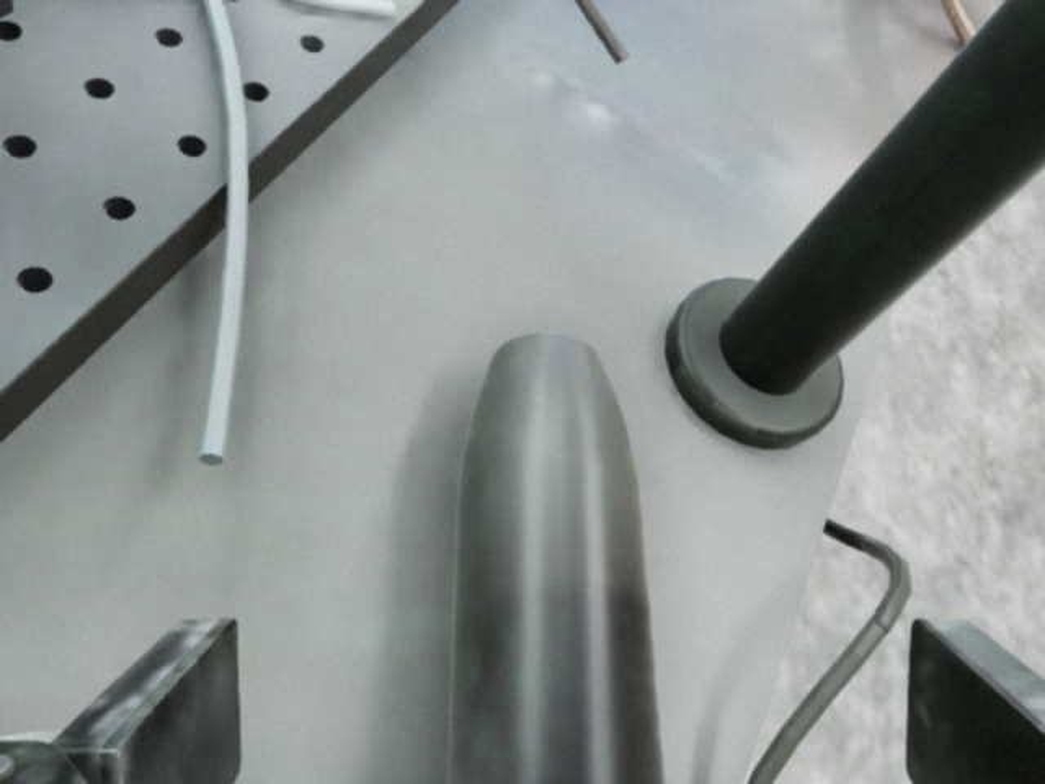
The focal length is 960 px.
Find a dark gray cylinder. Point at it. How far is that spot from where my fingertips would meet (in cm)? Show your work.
Where the fingertips would meet: pixel (564, 656), depth ≈ 13.7 cm
Dark gray cylinder: pixel (557, 500), depth ≈ 18.0 cm
Forward = object depth − fingertip depth = 18.0 − 13.7 = 4.3 cm
Right of the fingertips ≈ 0.1 cm
Down from the fingertips ≈ -1.7 cm
Straight-line distance = √(forward² + right² + down²) = √(4.3² + 0.1² + (-1.7)²) = 4.6 cm
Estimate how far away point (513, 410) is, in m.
0.194
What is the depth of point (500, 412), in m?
0.196
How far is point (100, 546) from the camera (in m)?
0.187
